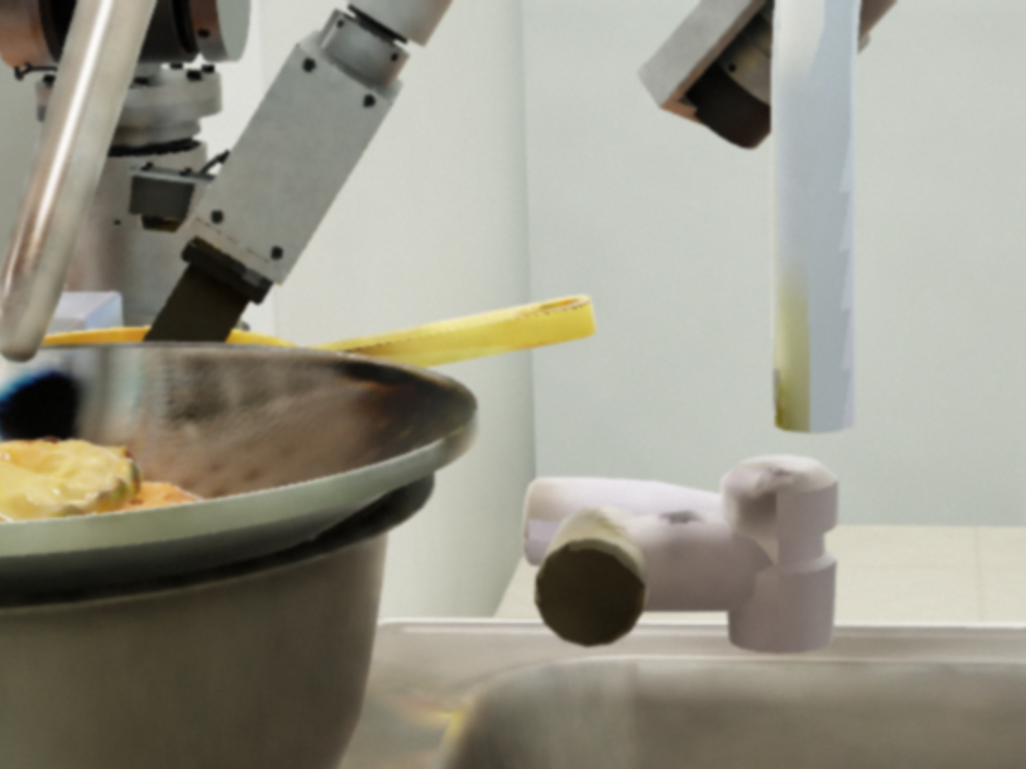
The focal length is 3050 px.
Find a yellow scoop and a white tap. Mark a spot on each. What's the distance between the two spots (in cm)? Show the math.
Yellow scoop: pixel (514, 331), depth ≈ 122.5 cm
White tap: pixel (753, 561), depth ≈ 80.2 cm
Gap across the image ≈ 8.4 cm
Depth gap = 122.5 - 80.2 = 42.3 cm
Distance = √(gap across the image² + depth gap²) = √(8.4² + 42.3²) = 43.1 cm
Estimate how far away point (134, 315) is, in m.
2.00
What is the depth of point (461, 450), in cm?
96.3
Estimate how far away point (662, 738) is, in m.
1.27
